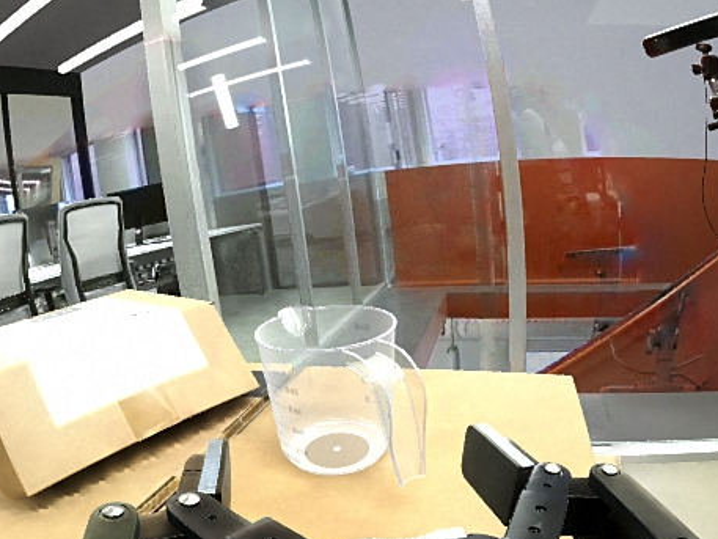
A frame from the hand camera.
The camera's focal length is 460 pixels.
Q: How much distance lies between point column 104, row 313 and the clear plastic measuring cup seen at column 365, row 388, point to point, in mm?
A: 246 millimeters
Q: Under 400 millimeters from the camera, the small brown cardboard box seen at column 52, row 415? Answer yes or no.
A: yes
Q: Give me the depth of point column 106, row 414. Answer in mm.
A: 256 millimeters
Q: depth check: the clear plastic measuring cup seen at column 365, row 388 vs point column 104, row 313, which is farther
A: point column 104, row 313
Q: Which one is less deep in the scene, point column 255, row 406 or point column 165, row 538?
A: point column 165, row 538
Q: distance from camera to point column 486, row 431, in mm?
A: 150 millimeters
